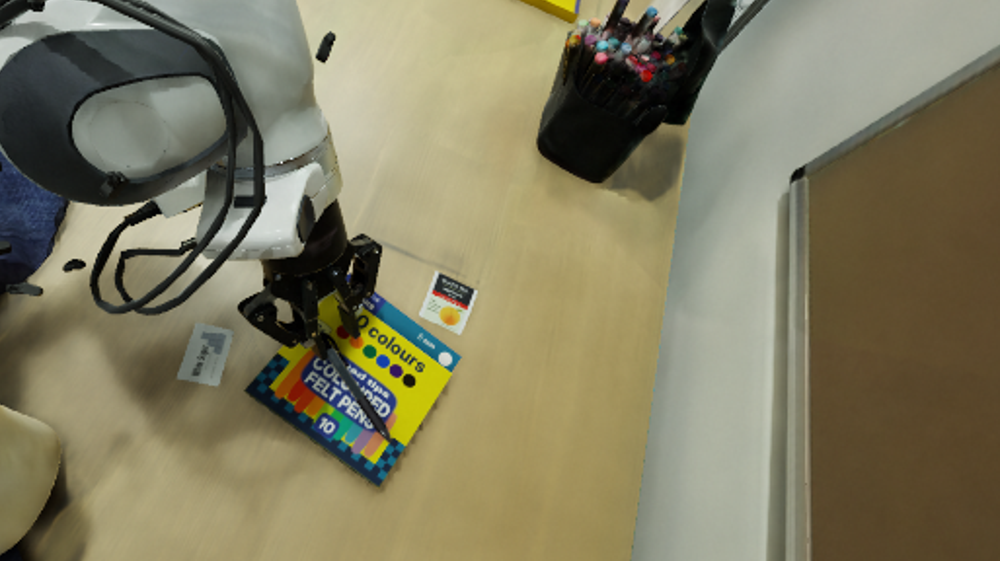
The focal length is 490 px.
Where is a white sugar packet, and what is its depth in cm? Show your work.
Pixel: (203, 349)
Endpoints: (197, 381), (213, 325)
Span in the image = √((213 − 197)² + (381 − 325)²) = 58 px
Real span ≈ 5.6 cm
Distance = focal length × real span / span in the image = 490 × 5.6 / 58 = 47.3 cm
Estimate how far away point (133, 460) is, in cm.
43.4
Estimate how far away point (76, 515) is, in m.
0.41
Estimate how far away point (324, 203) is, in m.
0.35
